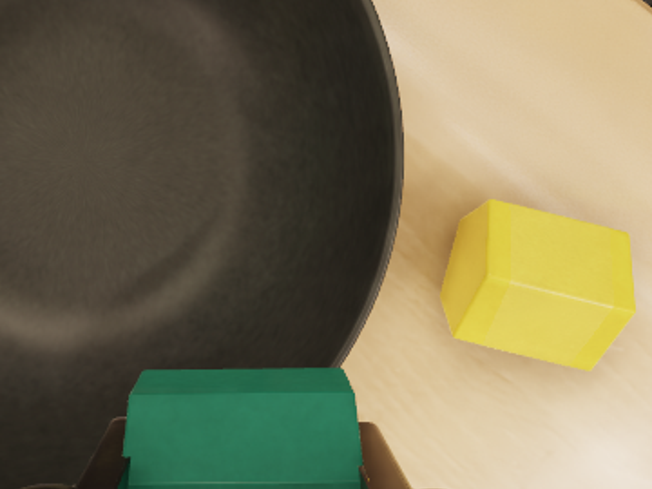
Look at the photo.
Let me know the depth of the spot at column 180, row 464. Reply in plain English.
Answer: Estimated at 0.115 m.
Kindly provide the distance between the yellow block @ column 578, row 288 and the spot at column 180, row 464. Reply in plain English.
Answer: Just about 0.127 m.
is the yellow block @ column 578, row 288 more distant from the lens than the spot at column 556, row 408
(yes/no)
Answer: no
